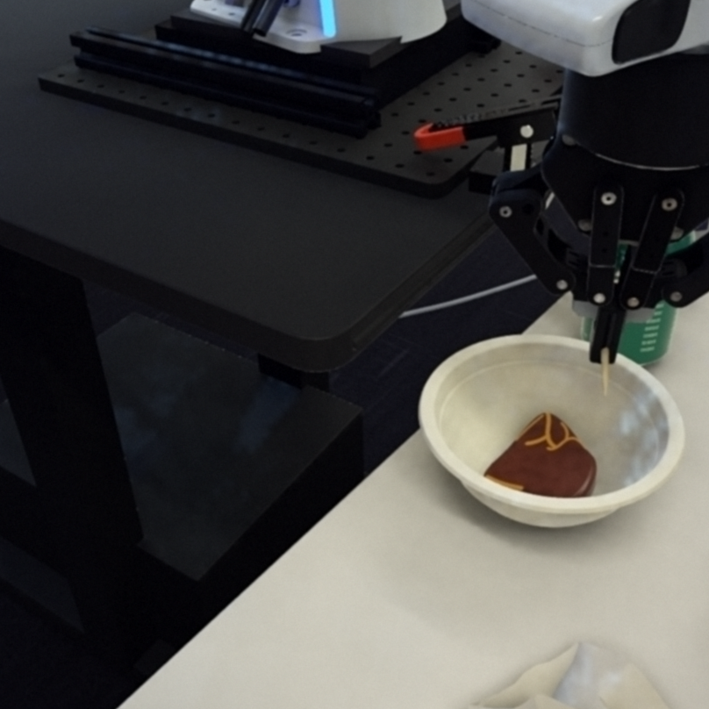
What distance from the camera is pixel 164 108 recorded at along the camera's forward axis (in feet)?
2.406

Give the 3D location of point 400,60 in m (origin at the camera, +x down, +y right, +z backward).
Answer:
(-0.238, 0.037, -0.721)

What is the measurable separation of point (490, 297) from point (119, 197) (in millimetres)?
1475

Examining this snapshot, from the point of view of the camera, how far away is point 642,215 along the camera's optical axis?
1.286ft

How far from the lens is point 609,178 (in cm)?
38.4

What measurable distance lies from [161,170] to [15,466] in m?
0.696

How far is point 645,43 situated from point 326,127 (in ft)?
1.384

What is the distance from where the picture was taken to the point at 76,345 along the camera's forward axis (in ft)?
2.979

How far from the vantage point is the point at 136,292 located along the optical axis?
571 mm

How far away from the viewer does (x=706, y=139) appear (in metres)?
0.341

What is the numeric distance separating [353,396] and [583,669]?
4.338 feet

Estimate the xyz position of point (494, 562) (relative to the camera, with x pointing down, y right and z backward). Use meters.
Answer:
(0.122, 0.082, -0.533)

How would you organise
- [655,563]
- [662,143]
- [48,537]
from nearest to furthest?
[662,143] → [655,563] → [48,537]

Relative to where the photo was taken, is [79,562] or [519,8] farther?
[79,562]

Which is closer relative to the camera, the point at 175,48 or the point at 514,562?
the point at 514,562

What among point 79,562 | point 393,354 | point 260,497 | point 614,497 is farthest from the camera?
point 393,354

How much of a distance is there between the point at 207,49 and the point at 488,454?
0.418 meters

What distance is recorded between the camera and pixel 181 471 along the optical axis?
3.958 ft

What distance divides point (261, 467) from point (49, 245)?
2.146 feet

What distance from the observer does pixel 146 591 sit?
116.4 cm

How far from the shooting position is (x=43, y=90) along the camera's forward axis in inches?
31.59

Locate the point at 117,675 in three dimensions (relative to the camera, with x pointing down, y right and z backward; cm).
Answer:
(46.1, -34.2, -130.9)

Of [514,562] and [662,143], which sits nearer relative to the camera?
[662,143]
